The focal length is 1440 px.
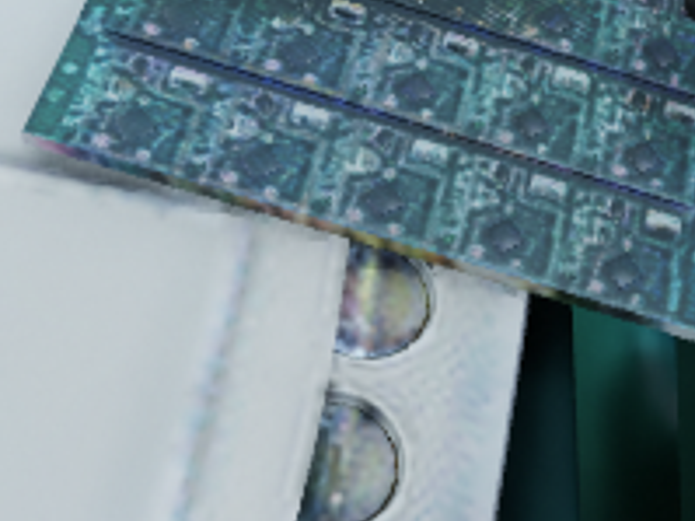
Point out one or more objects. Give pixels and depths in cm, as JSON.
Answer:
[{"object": "white board", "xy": [417, 456], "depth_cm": 22.0}, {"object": "circuit board panel", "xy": [497, 19], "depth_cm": 25.5}]

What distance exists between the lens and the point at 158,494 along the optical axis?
21.3 centimetres

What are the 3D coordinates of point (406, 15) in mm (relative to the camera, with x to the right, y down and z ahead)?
(10, -43, 252)

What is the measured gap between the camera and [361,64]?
0.246 m

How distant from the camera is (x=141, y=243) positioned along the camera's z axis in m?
0.231

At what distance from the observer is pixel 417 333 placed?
23.2 cm

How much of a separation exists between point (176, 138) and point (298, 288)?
1.23 inches

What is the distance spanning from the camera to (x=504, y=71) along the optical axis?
25.0cm

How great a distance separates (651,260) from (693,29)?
50mm

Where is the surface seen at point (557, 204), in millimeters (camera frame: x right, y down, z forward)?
(35, -9, 239)

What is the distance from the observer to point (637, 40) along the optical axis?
257mm

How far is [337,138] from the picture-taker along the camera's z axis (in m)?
0.239

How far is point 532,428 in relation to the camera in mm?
240
